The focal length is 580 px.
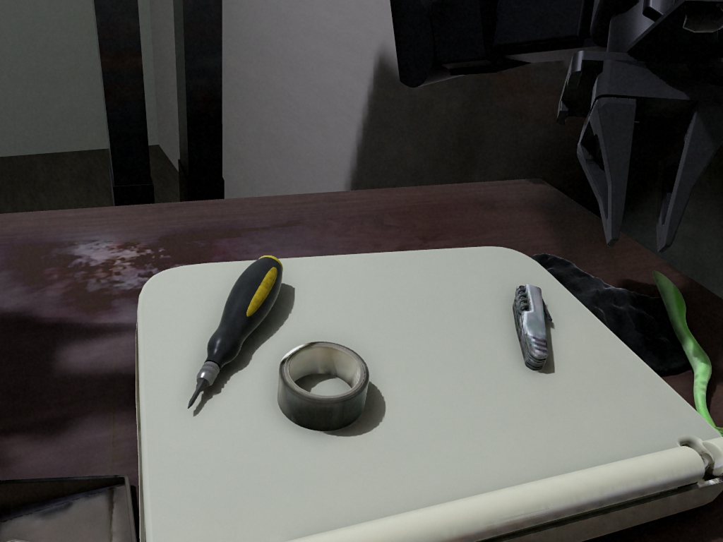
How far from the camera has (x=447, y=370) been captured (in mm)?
290

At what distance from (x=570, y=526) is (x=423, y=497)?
0.066m

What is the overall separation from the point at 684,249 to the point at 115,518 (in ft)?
1.798

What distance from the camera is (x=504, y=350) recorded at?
311 millimetres

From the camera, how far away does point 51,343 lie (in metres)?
0.324

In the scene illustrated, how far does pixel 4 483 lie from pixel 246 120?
1.361 metres

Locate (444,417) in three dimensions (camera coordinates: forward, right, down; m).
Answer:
(0.263, 0.038, 0.067)

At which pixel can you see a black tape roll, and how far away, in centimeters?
(296, 364), 26.4 centimeters

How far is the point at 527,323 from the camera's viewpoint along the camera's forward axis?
12.44 inches

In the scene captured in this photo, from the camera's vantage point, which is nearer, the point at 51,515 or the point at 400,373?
the point at 51,515

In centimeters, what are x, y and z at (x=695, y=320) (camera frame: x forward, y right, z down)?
(43.0, 24.9, 3.7)

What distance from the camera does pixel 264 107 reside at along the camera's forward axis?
138.3cm

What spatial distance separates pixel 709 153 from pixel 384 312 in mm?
194

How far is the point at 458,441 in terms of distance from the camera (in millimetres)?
252

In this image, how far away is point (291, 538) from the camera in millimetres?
203

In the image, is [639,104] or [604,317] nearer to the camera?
[639,104]

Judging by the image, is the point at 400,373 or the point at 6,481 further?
the point at 400,373

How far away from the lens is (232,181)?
1.679m
